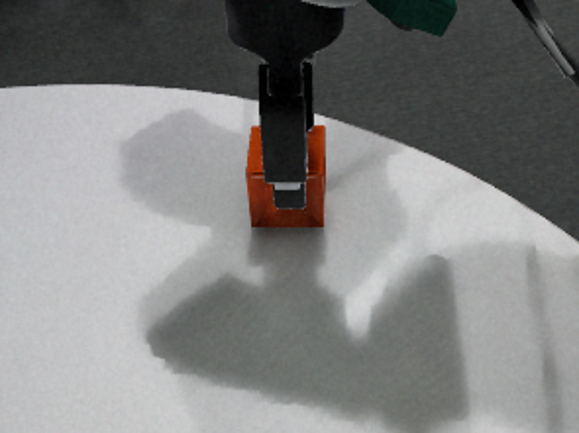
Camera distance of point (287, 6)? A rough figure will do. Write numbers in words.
sixty-one centimetres
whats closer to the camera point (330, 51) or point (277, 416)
point (277, 416)
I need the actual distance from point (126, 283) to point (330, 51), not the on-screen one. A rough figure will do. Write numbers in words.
one hundred fifty-two centimetres
